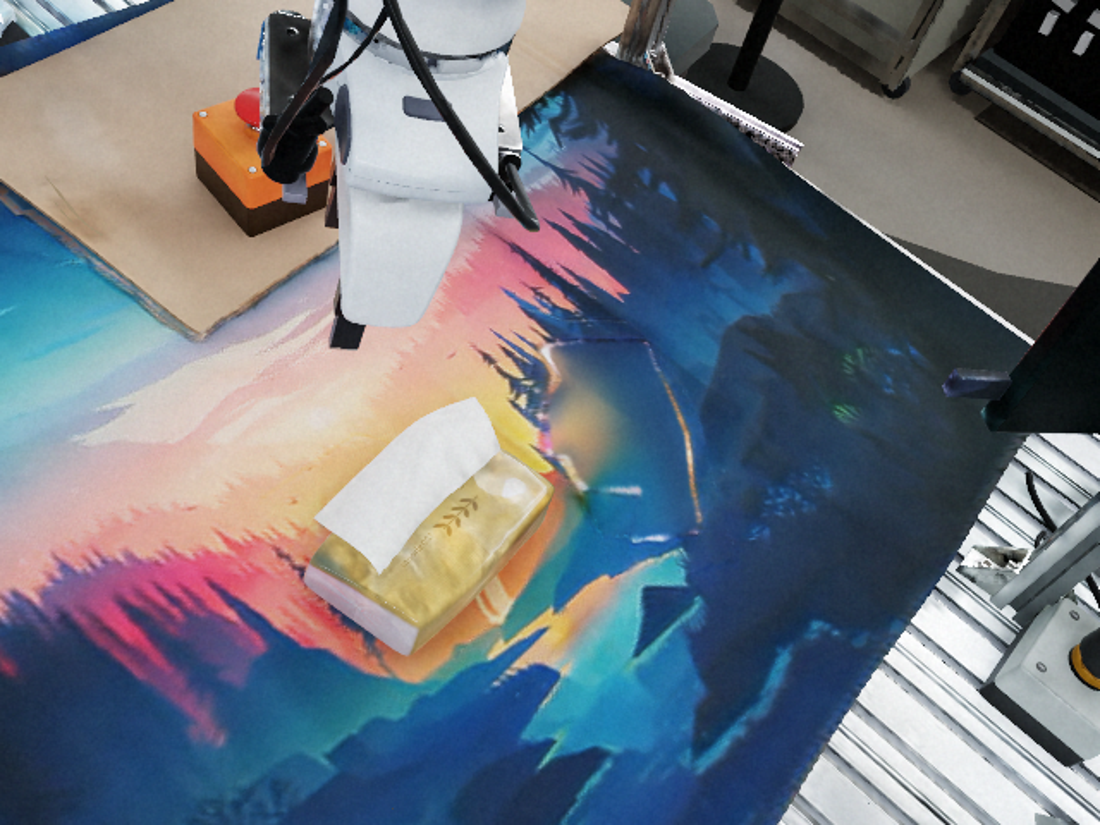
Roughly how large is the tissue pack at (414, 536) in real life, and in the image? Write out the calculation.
Actual size ≈ 14.3 cm
Edge pixels: (338, 610), (506, 450)
Size in the image = sqrt((506 - 338)^2 + (610 - 450)^2) = 232 px
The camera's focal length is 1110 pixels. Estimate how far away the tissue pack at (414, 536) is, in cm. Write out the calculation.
Depth = focal length * actual size / size in the image = 1110 * 14.3 / 232 = 68.4 cm
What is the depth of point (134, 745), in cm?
59.7
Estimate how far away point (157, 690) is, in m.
0.618
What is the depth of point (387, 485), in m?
0.663
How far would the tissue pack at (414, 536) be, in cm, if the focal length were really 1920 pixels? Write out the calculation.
Depth = focal length * actual size / size in the image = 1920 * 14.3 / 232 = 118.3 cm
